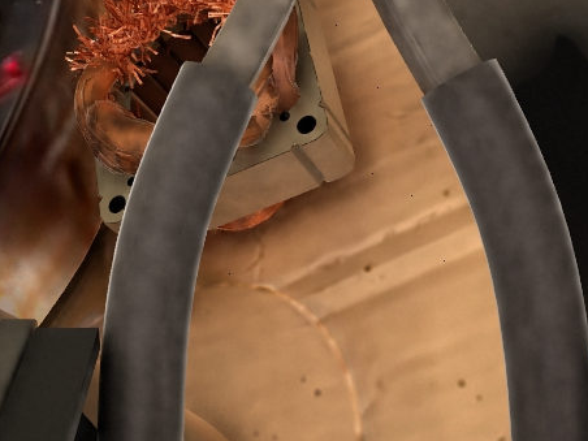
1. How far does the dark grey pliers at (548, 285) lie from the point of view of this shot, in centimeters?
Approximately 12.1 centimeters.
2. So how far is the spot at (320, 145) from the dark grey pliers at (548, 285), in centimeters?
About 17.2 centimeters.
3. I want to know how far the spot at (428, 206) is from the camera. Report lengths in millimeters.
Roughly 306 millimeters from the viewpoint.
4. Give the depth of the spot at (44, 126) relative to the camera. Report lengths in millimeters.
About 319 millimeters from the camera.
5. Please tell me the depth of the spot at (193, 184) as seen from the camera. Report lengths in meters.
That's 0.120 meters.
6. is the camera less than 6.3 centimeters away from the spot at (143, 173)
nope
